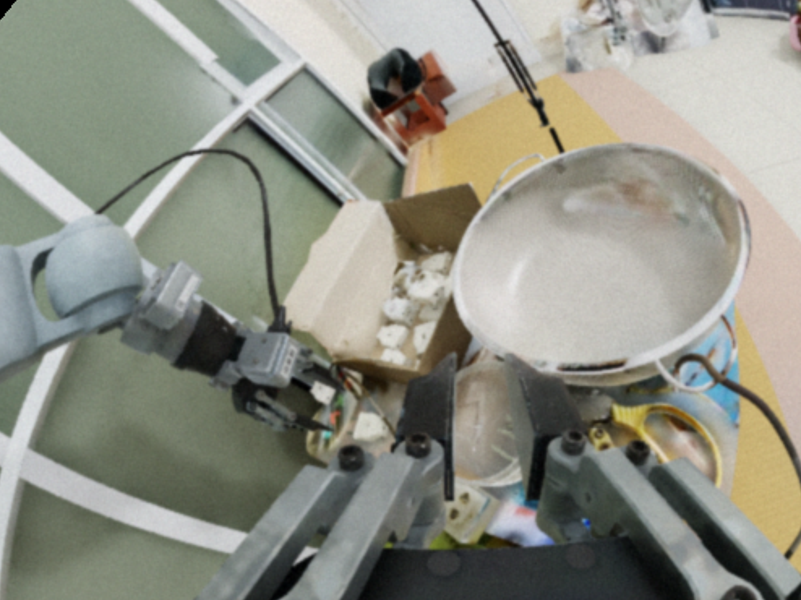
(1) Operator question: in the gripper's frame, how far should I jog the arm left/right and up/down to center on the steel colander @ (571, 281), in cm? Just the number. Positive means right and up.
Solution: 11.7, -3.0
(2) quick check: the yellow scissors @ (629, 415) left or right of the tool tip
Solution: right
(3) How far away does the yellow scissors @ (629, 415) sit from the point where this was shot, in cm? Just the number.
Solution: 28.8
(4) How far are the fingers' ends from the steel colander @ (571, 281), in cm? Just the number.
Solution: 29.8
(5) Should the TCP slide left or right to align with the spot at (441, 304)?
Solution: left
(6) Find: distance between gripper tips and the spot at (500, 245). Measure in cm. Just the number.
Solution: 32.3
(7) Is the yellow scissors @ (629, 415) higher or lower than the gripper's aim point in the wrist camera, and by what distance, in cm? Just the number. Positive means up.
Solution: -10.7
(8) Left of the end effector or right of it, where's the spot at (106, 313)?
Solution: left
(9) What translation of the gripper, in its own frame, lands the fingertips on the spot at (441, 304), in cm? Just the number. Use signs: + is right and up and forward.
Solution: -2.7, -7.8, 32.8
